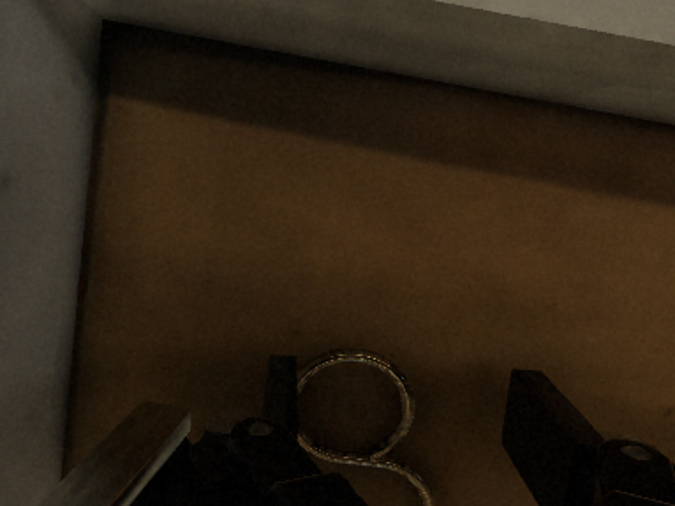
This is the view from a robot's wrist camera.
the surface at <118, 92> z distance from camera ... 0.151 metres.
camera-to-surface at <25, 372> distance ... 0.133 metres.
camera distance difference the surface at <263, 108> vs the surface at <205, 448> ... 0.036 metres.
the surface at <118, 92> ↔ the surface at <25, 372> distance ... 0.070 metres.
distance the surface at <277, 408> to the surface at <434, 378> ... 0.060 metres.
